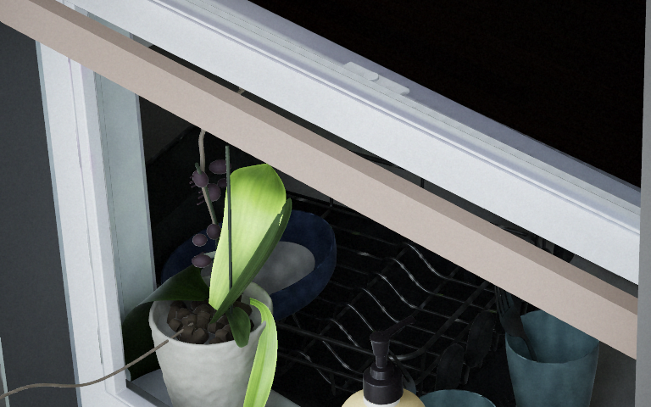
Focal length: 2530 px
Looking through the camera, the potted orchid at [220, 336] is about 1.99 m away.
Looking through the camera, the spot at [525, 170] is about 1.49 m away.
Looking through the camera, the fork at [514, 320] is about 2.39 m away.
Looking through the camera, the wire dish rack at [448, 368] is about 2.34 m away.
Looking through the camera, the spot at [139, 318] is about 2.07 m away.
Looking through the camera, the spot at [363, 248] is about 2.71 m away.
